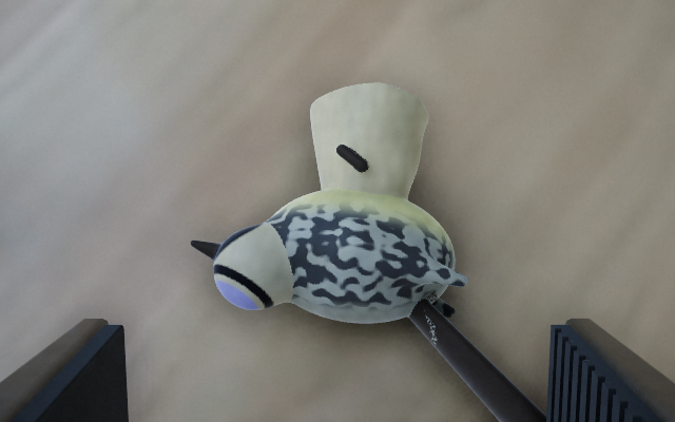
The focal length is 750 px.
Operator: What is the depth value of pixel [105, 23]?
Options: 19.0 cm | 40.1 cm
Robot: 19.0 cm
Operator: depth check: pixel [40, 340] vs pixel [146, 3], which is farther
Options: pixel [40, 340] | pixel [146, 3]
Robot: pixel [146, 3]
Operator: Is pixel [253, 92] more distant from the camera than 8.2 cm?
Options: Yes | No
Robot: Yes
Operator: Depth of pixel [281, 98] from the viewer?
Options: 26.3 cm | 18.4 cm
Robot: 18.4 cm
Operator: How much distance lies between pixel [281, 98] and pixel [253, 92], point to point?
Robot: 0.7 cm
